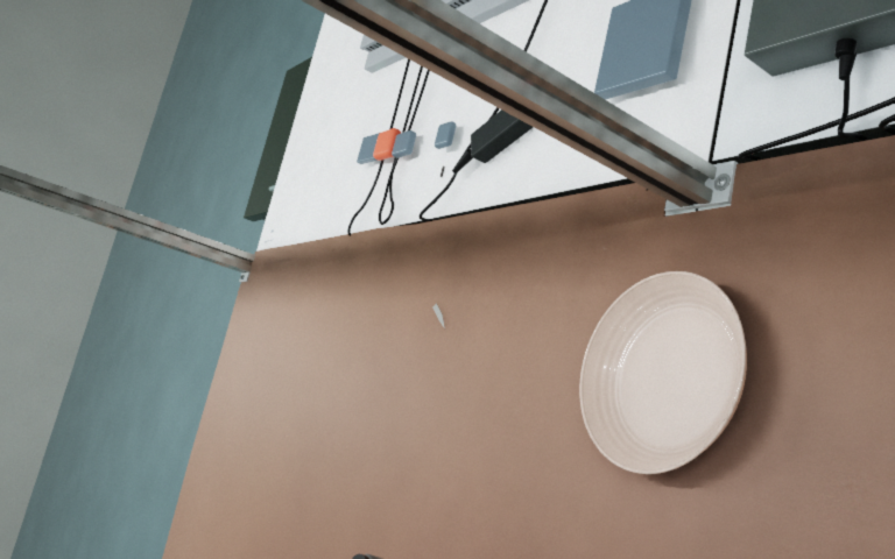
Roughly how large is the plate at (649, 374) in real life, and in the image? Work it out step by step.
True size ≈ 19.6 cm
Edge pixels: (617, 465), (709, 280)
Apparent size = √((709 - 617)² + (465 - 280)²) = 207 px
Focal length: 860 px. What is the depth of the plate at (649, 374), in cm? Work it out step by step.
Distance = focal length · true size / apparent size = 860 · 19.6 / 207 = 81.4 cm
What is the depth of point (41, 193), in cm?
161.1
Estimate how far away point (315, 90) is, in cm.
188.8
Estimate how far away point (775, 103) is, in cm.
86.0
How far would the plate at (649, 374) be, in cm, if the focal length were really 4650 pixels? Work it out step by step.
Distance = focal length · true size / apparent size = 4650 · 19.6 / 207 = 440.3 cm
